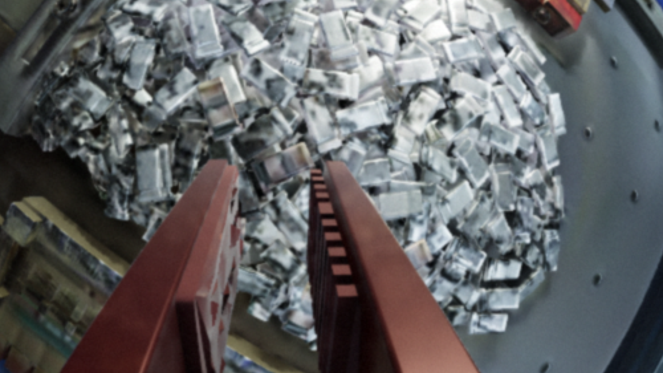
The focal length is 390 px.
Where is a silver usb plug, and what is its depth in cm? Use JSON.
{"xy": [337, 89], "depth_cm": 11.4}
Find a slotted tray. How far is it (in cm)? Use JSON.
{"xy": [43, 259], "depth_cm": 11.3}
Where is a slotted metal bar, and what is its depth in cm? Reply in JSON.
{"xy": [635, 8], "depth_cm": 13.6}
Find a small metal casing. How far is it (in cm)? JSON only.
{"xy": [218, 121], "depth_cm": 10.7}
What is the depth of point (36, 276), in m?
0.115
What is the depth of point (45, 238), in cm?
11.3
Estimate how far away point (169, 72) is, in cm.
11.5
